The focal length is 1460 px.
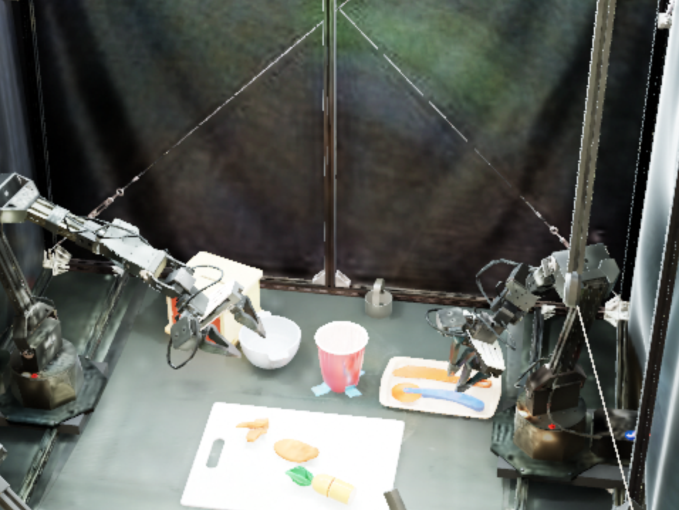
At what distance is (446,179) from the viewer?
9.438 feet

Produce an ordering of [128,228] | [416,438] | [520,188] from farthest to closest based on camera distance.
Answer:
1. [520,188]
2. [416,438]
3. [128,228]

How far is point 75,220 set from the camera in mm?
2490

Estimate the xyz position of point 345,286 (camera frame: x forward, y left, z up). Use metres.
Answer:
(3.039, -0.013, -0.065)

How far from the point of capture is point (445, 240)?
9.710ft

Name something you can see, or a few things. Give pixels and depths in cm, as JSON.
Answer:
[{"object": "toy pizza cutter", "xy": [405, 392], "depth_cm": 277.6}, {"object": "red party cup", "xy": [341, 368], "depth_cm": 274.6}, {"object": "beige tray", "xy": [480, 394], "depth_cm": 278.5}]

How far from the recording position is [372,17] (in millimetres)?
2703

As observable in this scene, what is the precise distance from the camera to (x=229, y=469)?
261.2 cm

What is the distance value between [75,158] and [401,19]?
2.455 ft

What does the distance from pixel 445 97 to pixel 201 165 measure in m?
0.522

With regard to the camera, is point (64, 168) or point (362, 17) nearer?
point (362, 17)

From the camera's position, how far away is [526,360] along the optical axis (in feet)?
9.437

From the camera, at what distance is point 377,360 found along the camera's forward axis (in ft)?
9.432

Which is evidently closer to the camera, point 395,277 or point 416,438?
point 416,438

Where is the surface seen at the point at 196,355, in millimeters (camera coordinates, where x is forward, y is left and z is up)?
(2886, 282, -199)

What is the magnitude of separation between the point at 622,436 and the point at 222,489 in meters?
0.712

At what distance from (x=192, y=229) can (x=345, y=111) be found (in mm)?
444

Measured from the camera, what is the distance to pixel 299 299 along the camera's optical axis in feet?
9.973
